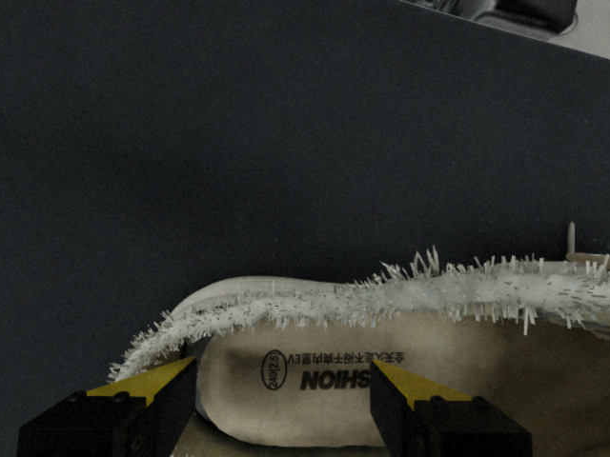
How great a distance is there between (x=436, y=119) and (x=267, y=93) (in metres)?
0.100

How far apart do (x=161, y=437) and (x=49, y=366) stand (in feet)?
0.351

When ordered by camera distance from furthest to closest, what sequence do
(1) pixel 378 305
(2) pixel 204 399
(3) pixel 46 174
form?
(3) pixel 46 174, (2) pixel 204 399, (1) pixel 378 305

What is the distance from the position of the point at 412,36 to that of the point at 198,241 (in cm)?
17.5

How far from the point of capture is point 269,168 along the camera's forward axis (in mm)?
147

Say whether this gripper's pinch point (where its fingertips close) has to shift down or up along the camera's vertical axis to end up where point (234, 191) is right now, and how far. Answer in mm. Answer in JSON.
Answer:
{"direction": "up", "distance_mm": 83}

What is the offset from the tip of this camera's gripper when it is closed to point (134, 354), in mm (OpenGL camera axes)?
(-50, 19, 14)

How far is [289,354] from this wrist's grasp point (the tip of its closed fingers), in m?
0.018

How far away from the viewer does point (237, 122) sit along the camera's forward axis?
148 mm

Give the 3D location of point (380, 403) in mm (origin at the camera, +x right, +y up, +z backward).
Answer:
(25, -59, -90)

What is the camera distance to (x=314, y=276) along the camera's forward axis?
14.4 centimetres

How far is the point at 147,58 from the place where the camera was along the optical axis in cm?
14.7

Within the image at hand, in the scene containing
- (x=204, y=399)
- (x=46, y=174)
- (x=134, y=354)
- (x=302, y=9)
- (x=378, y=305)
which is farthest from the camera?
(x=302, y=9)

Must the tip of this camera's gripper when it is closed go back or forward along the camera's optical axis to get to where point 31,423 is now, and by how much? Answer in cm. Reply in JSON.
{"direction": "back", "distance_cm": 4.9}

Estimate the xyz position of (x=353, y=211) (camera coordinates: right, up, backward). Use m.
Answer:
(0.027, 0.009, -0.149)

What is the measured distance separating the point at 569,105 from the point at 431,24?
9.8 cm

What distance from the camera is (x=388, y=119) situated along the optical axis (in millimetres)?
156

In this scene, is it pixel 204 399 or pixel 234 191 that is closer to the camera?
pixel 204 399

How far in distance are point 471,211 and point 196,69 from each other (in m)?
0.177

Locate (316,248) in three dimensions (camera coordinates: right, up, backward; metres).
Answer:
(0.006, -0.011, -0.146)

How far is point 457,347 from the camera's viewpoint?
0.133 metres

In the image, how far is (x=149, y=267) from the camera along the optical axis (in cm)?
13.7

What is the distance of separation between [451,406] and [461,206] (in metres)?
0.117

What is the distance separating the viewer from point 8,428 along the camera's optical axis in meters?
0.124

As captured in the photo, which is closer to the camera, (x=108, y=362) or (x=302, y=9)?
(x=108, y=362)

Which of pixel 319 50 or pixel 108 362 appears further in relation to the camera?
pixel 319 50

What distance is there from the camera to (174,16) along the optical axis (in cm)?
15.1
